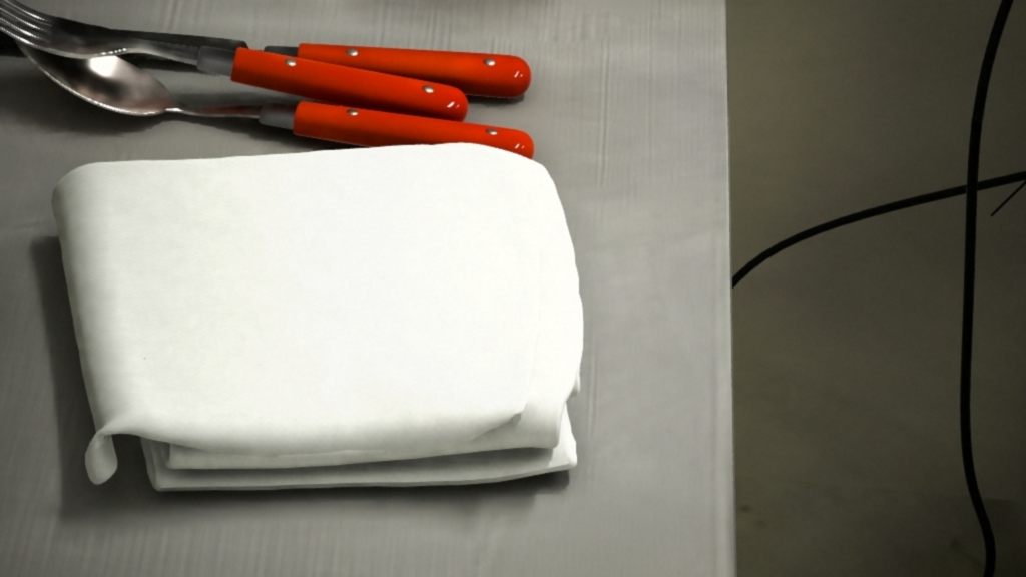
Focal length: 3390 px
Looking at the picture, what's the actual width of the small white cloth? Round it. about 16cm
